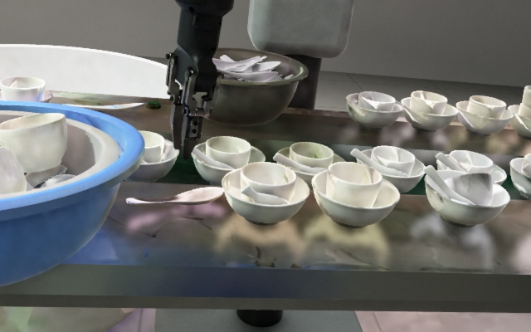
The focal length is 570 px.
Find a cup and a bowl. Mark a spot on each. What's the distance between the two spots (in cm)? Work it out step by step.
Cup: pixel (400, 156), depth ≈ 96.1 cm
Bowl: pixel (471, 121), depth ≈ 112.5 cm
Gap across the image ≈ 19.3 cm
Depth gap = 112.5 − 96.1 = 16.4 cm
Total distance = √(gap across the image² + depth gap²) = √(19.3² + 16.4²) = 25.3 cm
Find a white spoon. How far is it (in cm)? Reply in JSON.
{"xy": [200, 195], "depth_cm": 76.1}
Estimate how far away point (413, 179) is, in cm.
89.5
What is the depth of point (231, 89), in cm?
96.4
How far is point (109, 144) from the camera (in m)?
0.649
